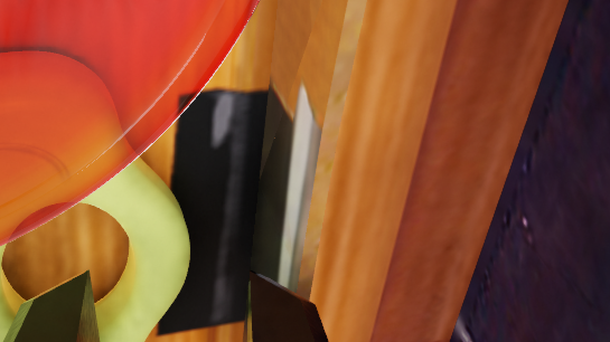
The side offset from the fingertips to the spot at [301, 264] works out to two centimetres right.
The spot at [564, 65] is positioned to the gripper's right.
